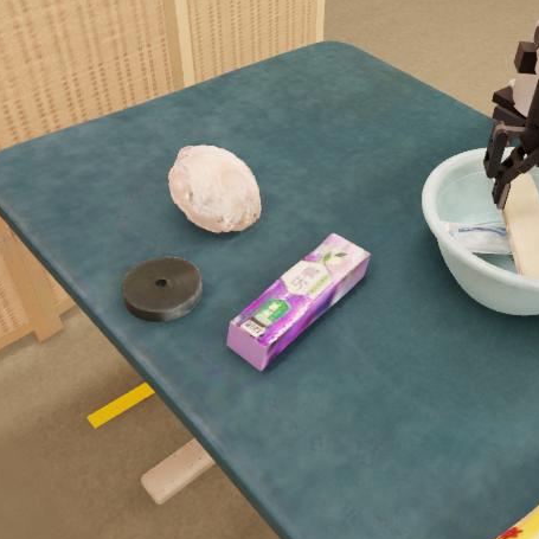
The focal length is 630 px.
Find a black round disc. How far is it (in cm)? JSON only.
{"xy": [158, 288], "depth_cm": 70.3}
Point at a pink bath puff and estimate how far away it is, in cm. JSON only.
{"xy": [209, 175], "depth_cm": 75.9}
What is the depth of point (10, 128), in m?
1.24
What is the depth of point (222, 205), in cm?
76.0
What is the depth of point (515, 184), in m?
0.81
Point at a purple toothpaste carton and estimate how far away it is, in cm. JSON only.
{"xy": [333, 264], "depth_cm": 72.3}
